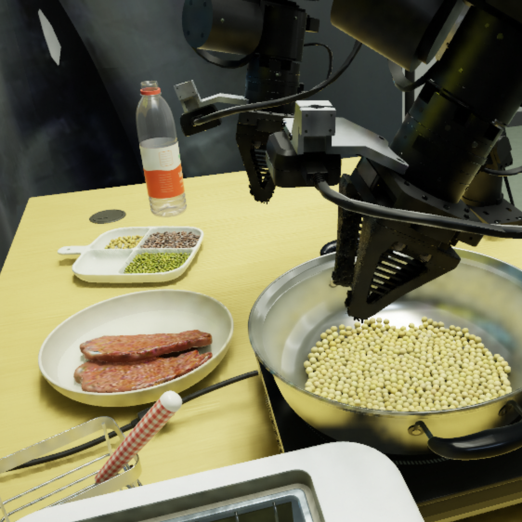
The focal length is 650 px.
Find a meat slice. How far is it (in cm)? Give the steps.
Position in the image: (134, 351)
Edge pixels: (80, 351), (211, 343)
Size in the image = √((211 - 80)² + (351 - 343)²) = 131 px
True size ≈ 14.2 cm
Distance = focal length · true size / size in the image = 650 · 14.2 / 131 = 70.5 cm
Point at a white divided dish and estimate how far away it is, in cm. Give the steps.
Position in the image: (163, 246)
Edge pixels: (60, 254), (194, 254)
Size in the image = 194 - 60 = 134 px
True size ≈ 20.4 cm
Distance = focal length · true size / size in the image = 650 · 20.4 / 134 = 99.0 cm
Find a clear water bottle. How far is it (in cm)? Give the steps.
Position in the image: (163, 198)
Edge pixels: (149, 80), (169, 217)
Size in the image = √((169 - 149)² + (217 - 80)²) = 138 px
True size ≈ 22.4 cm
Distance = focal length · true size / size in the image = 650 · 22.4 / 138 = 105.5 cm
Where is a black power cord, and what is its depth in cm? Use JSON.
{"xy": [49, 459], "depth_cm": 60.1}
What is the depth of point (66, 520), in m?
0.340
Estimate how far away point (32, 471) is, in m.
0.600
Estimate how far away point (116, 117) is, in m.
1.655
